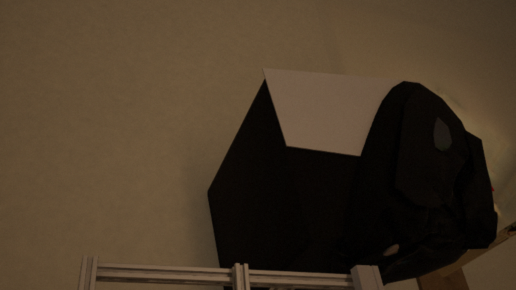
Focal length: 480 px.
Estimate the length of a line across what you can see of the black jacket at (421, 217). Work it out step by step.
Actual size ≈ 42.0 cm
Edge pixels: (404, 279), (452, 111)
Apparent size = sqrt((452 - 404)^2 + (279 - 111)^2) = 175 px
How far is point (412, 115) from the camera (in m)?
1.075
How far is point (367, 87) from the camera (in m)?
1.146
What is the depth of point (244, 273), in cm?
69.4
